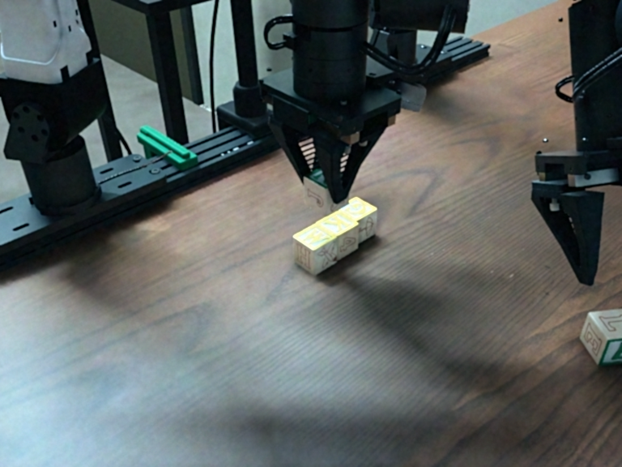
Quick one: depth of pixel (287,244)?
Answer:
61.4 centimeters.
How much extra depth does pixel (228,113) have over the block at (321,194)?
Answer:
24.5 centimeters.
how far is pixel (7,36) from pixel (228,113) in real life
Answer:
30.4 centimeters.
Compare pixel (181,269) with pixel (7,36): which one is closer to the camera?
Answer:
Pixel (7,36).
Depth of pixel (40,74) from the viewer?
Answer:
51.6 centimeters.
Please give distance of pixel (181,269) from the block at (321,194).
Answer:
15.7 centimeters.
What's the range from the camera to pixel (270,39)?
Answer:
212.8 centimeters.
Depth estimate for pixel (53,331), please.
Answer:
52.3 centimeters.
